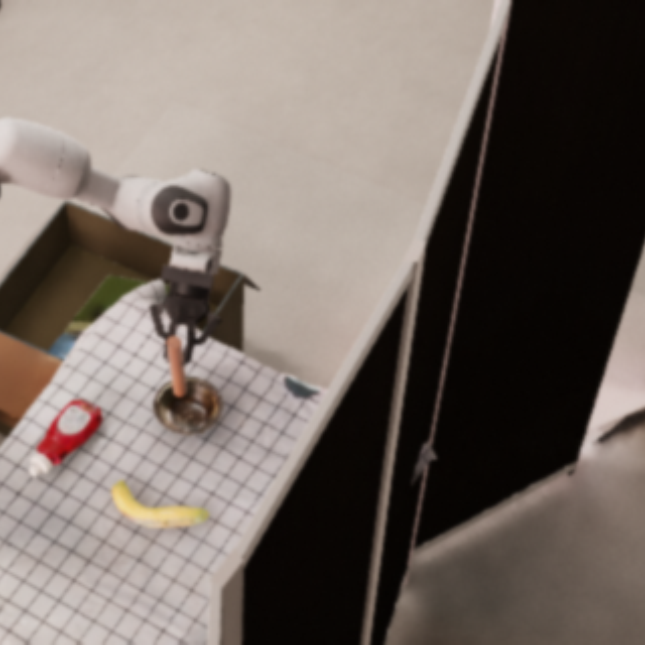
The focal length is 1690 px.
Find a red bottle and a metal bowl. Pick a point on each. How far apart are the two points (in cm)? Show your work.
Red bottle: pixel (69, 426), depth ≈ 317.2 cm
Metal bowl: pixel (190, 406), depth ≈ 326.5 cm
Offset across the image ≈ 22.2 cm
Depth offset = 326.5 − 317.2 = 9.3 cm
Straight-line distance = √(offset across the image² + depth offset²) = √(22.2² + 9.3²) = 24.1 cm
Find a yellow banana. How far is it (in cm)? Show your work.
Pixel: (130, 502)
Edge pixels: (113, 495), (193, 524)
Apparent size = √((193 − 113)² + (524 − 495)²) = 85 px
Physical size ≈ 15.8 cm
Distance from the camera = focal length × physical size / apparent size = 1690 × 15.8 / 85 = 314.1 cm
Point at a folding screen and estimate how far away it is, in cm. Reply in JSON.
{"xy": [557, 279], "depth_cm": 329.3}
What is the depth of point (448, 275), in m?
2.749
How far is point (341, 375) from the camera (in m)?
2.047
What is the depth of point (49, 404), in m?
3.254
